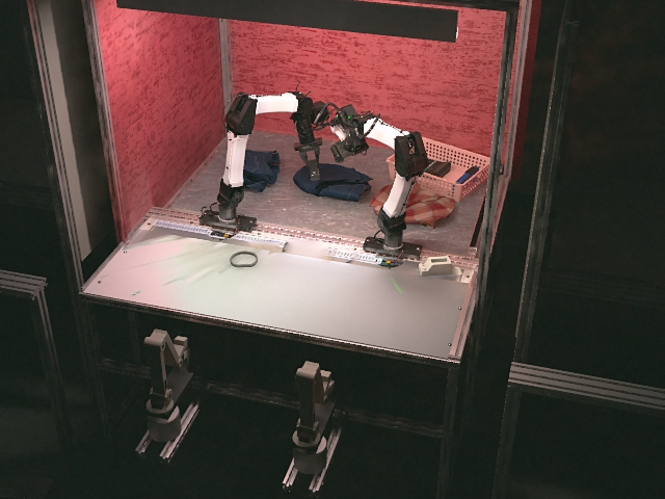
### Verify: pixel [457, 142] has smaller depth from the camera than the white tape dispenser at [436, 263].
A. Yes B. No
B

### How much distance separates the camera from the dark blue denim garment at [343, 189]?
A. 6.73m B. 0.91m C. 3.45m D. 1.77m
C

### What's the camera's distance to pixel [62, 405]?
A. 1.79m B. 3.30m
B

### From the dark blue denim garment at [343, 189], how far is the white tape dispenser at [436, 263]?
A. 2.37m B. 1.16m C. 0.57m D. 0.28m
C

### How far does pixel [533, 55] sit from pixel [617, 130]?
A. 0.77m B. 0.25m C. 1.33m D. 0.44m
D

### How far away from the viewer does pixel [309, 191] sit?
A. 1.06m B. 3.50m C. 1.92m D. 6.35m
B

### From the camera, how far is pixel [158, 307]?
A. 1.88m B. 2.92m
B

